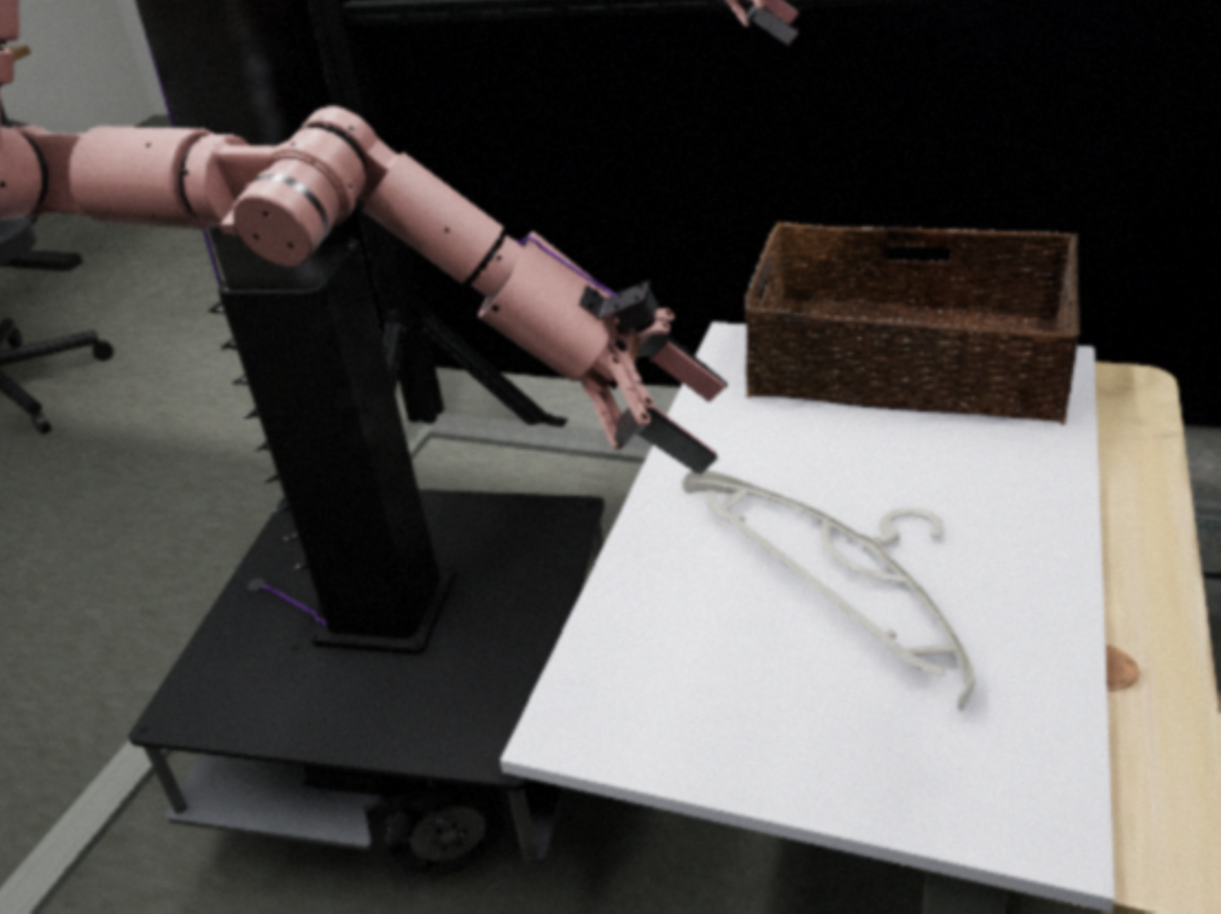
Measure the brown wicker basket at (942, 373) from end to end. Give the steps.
Physical span ≈ 37.9 cm
Opposite edges: (745, 309), (1079, 329)
Span in the image = √((1079 − 745)² + (329 − 309)²) = 335 px
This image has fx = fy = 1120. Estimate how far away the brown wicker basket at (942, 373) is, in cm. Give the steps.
Depth = focal length × physical span / span in the image = 1120 × 37.9 / 335 = 126.7 cm
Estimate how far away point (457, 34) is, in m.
2.359
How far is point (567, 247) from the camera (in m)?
2.563
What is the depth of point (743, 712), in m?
1.028
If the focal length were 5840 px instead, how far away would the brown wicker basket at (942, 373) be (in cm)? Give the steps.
Depth = focal length × physical span / span in the image = 5840 × 37.9 / 335 = 660.7 cm
